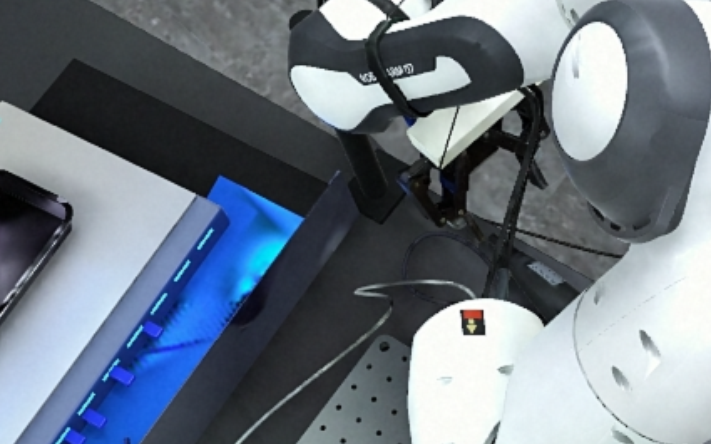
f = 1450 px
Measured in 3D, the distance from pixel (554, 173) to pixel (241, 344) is 105 cm.
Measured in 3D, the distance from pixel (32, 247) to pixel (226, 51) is 126 cm.
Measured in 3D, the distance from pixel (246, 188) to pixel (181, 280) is 12 cm.
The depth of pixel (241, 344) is 144 cm.
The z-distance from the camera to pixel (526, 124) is 130 cm.
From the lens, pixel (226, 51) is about 266 cm away.
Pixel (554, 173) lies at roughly 237 cm from the camera.
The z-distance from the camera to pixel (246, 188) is 147 cm.
